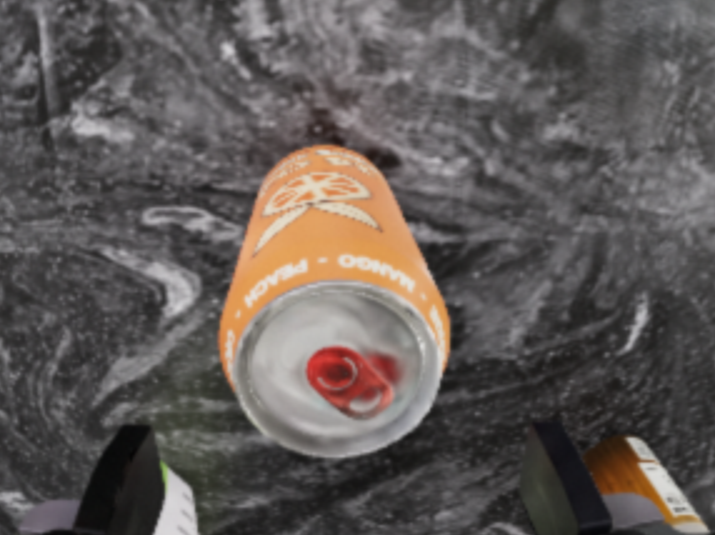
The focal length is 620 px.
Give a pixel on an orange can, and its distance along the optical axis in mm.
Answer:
[333,318], 157 mm

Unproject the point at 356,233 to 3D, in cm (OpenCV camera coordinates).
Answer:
(0.0, -0.9, 16.7)

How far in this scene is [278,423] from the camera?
0.558 feet

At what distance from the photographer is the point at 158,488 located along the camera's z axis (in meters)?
0.135

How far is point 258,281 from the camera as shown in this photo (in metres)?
0.160

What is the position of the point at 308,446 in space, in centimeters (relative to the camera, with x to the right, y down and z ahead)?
(-1.3, 5.1, 17.0)

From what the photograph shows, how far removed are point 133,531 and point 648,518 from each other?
0.338 feet

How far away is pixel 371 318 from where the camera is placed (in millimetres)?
157

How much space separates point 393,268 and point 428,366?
29 millimetres

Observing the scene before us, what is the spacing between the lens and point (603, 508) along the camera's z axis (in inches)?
4.30

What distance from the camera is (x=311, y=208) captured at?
7.45 inches

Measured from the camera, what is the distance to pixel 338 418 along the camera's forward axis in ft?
0.551

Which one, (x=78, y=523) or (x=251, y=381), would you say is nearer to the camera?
(x=78, y=523)

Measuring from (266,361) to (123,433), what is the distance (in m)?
0.044

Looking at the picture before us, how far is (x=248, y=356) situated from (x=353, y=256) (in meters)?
0.039

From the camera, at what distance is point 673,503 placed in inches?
12.01
